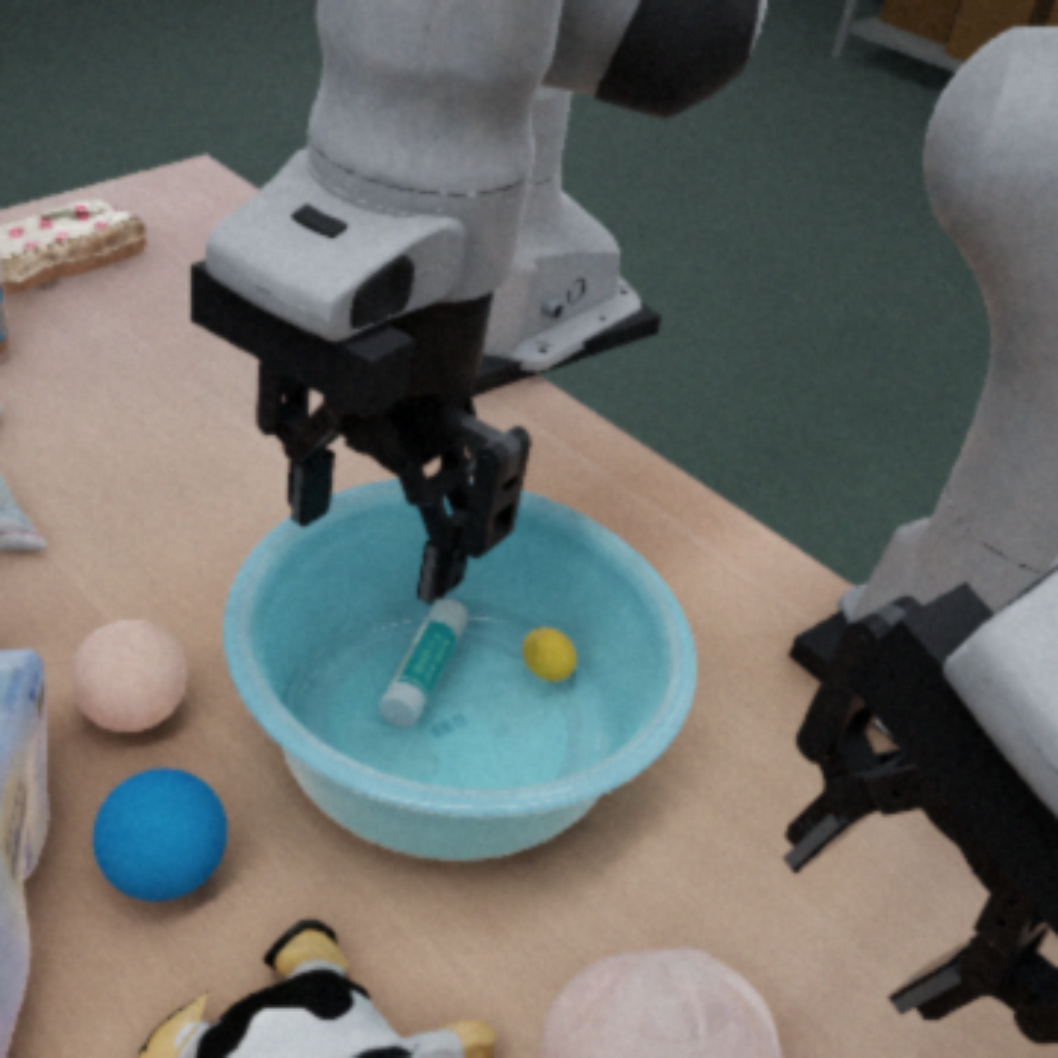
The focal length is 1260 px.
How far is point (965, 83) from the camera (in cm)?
56.1
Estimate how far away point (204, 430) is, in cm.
90.4
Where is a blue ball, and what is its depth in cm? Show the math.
Location: (180, 841)
Opposite edges: (160, 767), (160, 902)
Size in pixels = 902 - 767 = 135 px
Physical size ≈ 6.2 cm
Depth = focal length × physical size / size in pixels = 1260 × 6.2 / 135 = 57.9 cm
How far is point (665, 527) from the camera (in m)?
0.89
